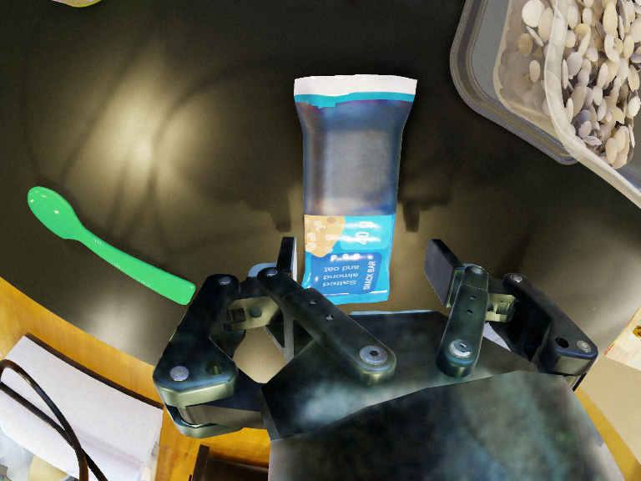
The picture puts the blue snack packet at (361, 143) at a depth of 0.151 m.
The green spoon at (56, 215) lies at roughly 0.172 m from the camera.
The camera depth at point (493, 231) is 0.192 m.
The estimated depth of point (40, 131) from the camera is 0.147 m.
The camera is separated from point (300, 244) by 0.192 m.
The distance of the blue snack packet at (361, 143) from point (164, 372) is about 0.134 m.
